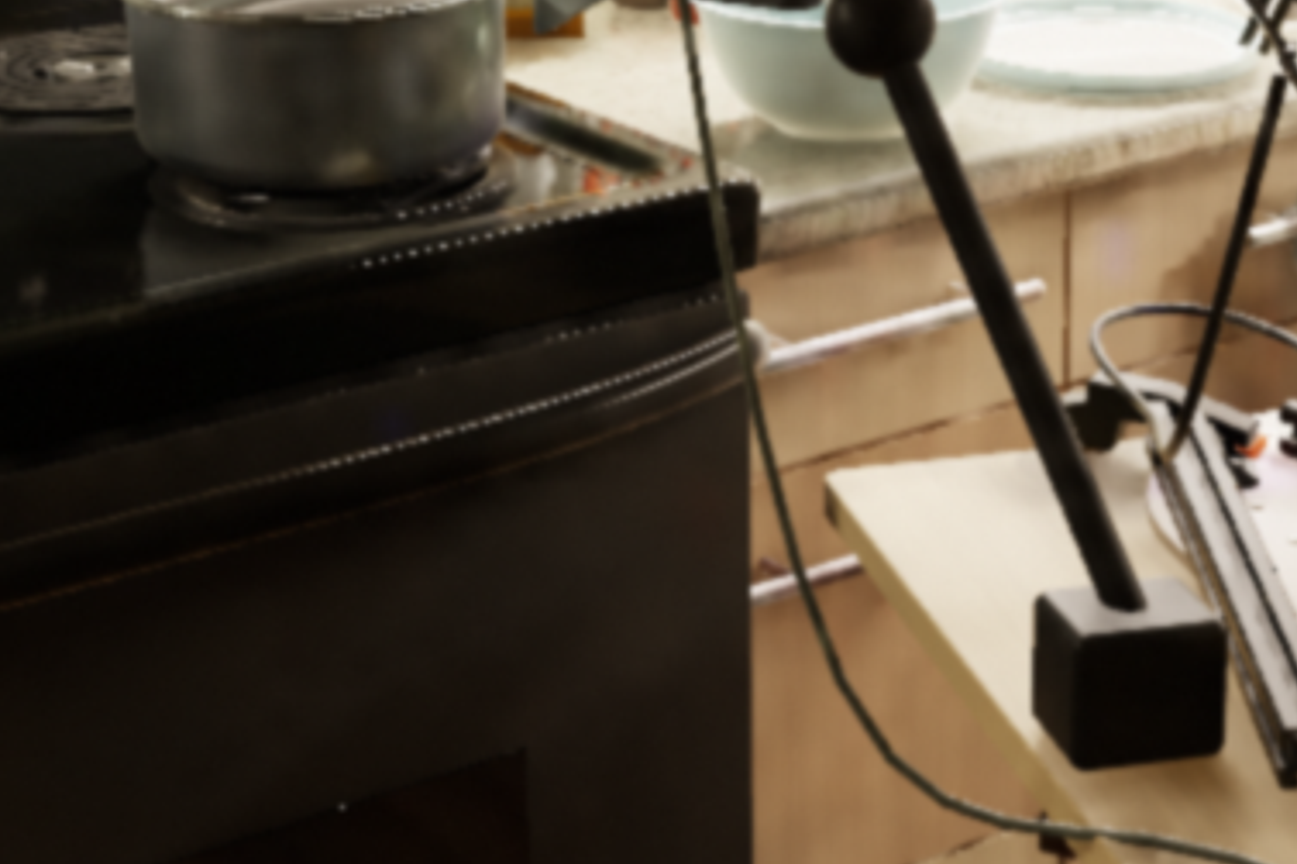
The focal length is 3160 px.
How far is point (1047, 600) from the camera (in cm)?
117.9
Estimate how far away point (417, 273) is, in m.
1.433
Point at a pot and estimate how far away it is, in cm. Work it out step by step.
Pixel: (390, 115)
Opposite edges: (134, 100), (505, 83)
Size in pixels = sqrt((505 - 134)**2 + (100 - 83)**2) = 371 px
Real size ~ 18.1 cm
Depth = focal length * real size / size in pixels = 3160 * 18.1 / 371 = 154.2 cm
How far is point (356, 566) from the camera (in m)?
1.453
